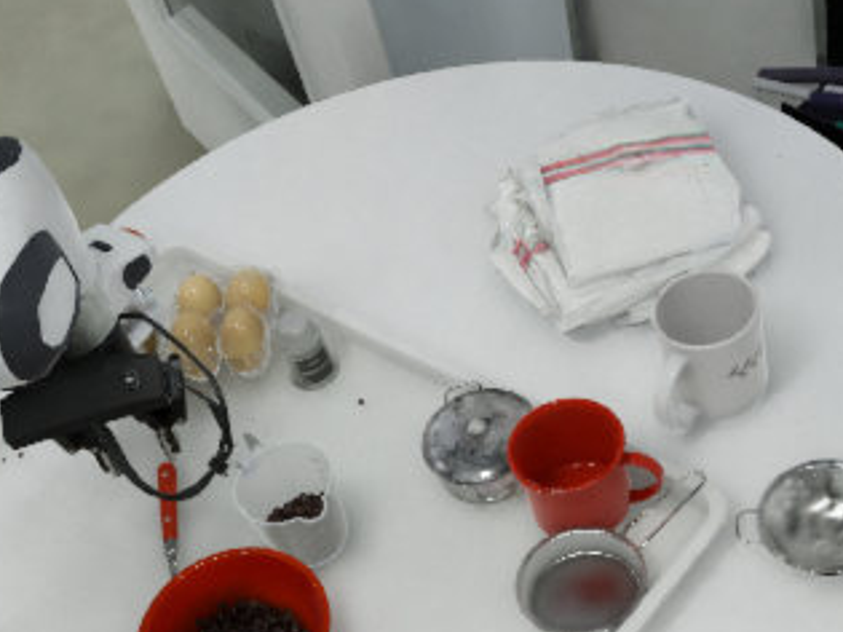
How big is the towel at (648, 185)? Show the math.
Real span ≈ 16.3 cm
Opposite edges: (544, 238), (715, 152)
Span in pixels = √((715 - 544)² + (238 - 152)²) = 191 px
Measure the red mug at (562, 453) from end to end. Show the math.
Real span ≈ 11.3 cm
Opposite edges: (527, 414), (623, 521)
Span in pixels = √((623 - 527)² + (521 - 414)²) = 144 px
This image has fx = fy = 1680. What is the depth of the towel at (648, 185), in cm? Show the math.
Distance from the camera = focal length × real span / span in pixels = 1680 × 16.3 / 191 = 143.4 cm
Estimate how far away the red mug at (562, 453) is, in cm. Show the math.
Distance from the camera = focal length × real span / span in pixels = 1680 × 11.3 / 144 = 131.8 cm
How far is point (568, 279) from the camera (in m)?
1.416
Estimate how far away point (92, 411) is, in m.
1.269
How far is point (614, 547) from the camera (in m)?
1.310
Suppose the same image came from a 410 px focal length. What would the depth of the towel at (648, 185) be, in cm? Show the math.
Distance from the camera = focal length × real span / span in pixels = 410 × 16.3 / 191 = 35.0 cm
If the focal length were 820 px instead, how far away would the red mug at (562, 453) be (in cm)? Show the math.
Distance from the camera = focal length × real span / span in pixels = 820 × 11.3 / 144 = 64.3 cm
